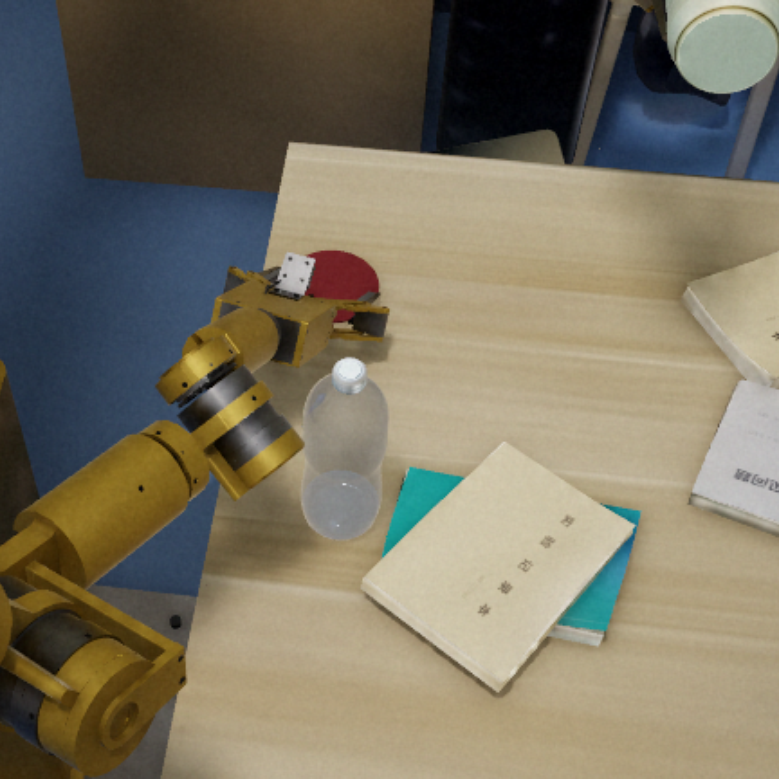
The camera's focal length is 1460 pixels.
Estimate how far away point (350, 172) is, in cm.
151.9
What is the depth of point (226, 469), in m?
1.04
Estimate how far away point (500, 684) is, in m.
1.15
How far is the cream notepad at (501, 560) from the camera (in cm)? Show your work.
Real span ~ 13.9 cm
Endpoints: (436, 505), (564, 613)
Span in the image = sqrt((564 - 436)**2 + (613 - 505)**2) = 167 px
Distance from the camera = focal length * real span / span in the image = 1460 * 13.9 / 167 = 121.5 cm
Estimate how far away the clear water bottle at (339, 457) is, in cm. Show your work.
Real span ~ 6.2 cm
Endpoints: (304, 454), (382, 461)
Span in the image = sqrt((382 - 304)**2 + (461 - 454)**2) = 78 px
Distance from the camera = focal length * real span / span in the image = 1460 * 6.2 / 78 = 116.1 cm
